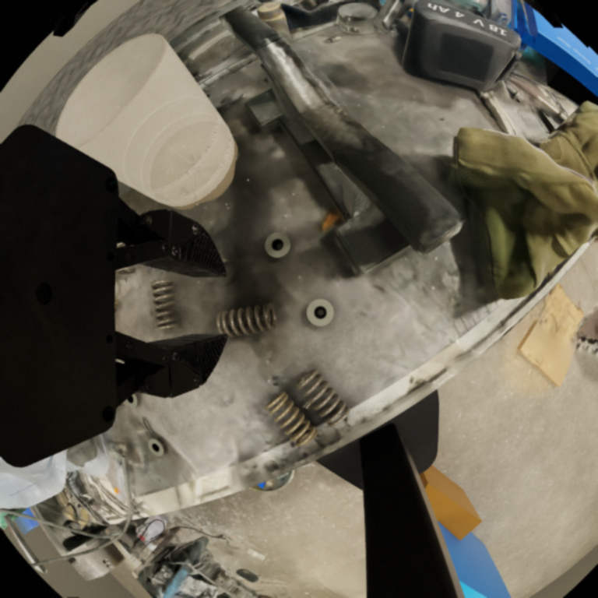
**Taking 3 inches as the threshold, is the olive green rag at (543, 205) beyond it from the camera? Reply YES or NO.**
YES

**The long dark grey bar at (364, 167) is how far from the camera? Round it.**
around 5 inches

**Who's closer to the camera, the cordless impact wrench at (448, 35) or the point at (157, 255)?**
the point at (157, 255)

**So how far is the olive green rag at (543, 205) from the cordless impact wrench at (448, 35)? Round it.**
around 8 inches

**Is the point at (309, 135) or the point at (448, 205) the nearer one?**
the point at (448, 205)

